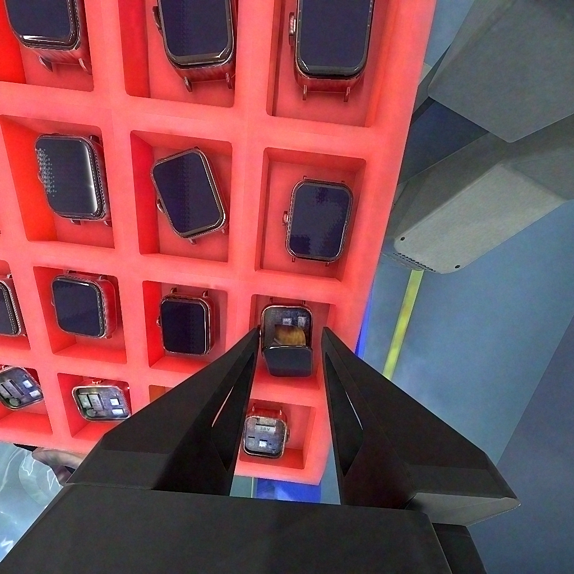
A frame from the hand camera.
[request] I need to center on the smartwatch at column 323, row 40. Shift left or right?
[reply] The smartwatch at column 323, row 40? right.
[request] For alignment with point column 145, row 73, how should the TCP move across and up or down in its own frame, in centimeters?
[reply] The gripper should go 8.3 centimetres left and 13.8 centimetres up.
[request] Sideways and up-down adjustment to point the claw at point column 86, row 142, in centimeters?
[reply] Translate 11.3 centimetres left and 10.5 centimetres up.
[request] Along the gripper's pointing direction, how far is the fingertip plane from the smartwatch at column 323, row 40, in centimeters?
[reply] Approximately 4.2 centimetres.
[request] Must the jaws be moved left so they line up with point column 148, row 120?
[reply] yes
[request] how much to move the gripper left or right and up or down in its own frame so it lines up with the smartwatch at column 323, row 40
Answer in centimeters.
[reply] It's 1.3 centimetres right and 14.2 centimetres up.
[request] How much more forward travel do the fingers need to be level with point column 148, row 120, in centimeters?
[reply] I'd say 3.3 centimetres.
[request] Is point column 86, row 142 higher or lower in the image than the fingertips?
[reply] Point column 86, row 142 is higher in the image.
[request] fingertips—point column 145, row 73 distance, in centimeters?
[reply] Around 17.0 centimetres, I'd say.
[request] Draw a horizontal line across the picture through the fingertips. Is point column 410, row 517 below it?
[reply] Yes.
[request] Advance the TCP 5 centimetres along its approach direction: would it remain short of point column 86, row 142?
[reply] no
